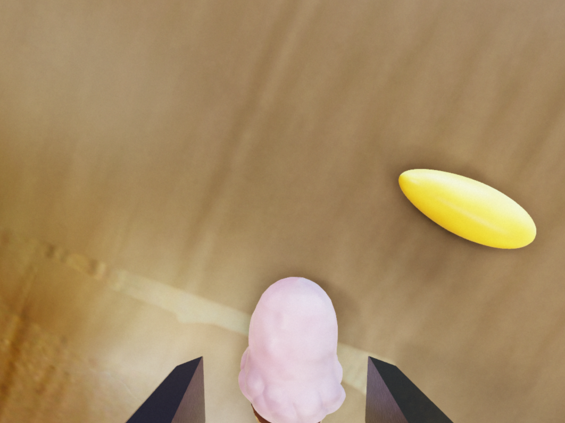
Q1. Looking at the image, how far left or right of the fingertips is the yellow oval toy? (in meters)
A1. right 0.063

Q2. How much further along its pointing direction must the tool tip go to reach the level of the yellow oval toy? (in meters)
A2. 0.018

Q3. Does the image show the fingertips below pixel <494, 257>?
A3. yes

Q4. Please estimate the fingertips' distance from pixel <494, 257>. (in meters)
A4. 0.111

